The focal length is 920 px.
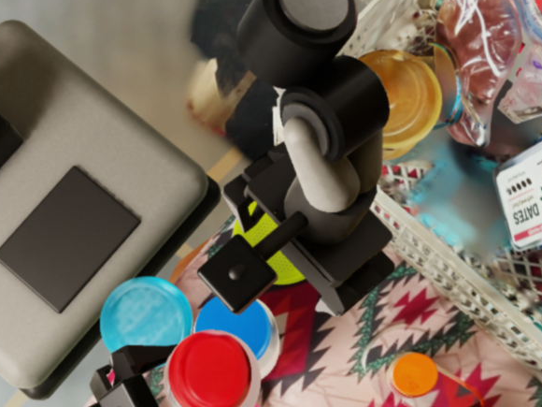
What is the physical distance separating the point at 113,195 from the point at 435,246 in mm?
662

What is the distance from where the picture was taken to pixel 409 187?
3.763ft

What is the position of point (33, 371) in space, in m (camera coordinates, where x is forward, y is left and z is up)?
(1.442, 0.379, -0.267)

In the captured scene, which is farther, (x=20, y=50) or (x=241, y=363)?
(x=20, y=50)

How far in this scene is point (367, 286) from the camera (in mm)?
698

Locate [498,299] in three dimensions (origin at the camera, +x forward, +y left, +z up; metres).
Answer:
(0.993, -0.244, -0.104)

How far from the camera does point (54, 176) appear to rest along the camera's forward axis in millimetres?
1512

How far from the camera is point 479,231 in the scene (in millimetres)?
1131

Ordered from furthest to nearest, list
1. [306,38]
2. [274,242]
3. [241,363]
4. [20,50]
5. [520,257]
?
1. [20,50]
2. [520,257]
3. [241,363]
4. [274,242]
5. [306,38]

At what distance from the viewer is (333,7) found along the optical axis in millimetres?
575

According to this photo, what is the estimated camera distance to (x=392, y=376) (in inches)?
40.84

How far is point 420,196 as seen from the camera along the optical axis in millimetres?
1144

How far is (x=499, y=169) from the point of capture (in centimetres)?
111.8

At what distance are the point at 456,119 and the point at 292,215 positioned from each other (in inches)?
18.66

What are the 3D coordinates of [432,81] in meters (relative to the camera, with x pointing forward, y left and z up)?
(1.099, -0.189, 0.142)

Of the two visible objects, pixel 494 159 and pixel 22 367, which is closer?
pixel 494 159

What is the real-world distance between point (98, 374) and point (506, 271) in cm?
54.7

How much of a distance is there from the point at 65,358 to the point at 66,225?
9.02 inches

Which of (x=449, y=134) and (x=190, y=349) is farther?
(x=449, y=134)

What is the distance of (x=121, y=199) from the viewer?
1.499m

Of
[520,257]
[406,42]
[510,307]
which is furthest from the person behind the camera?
[406,42]

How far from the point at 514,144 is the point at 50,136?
0.765 m

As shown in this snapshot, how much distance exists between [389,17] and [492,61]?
187 millimetres
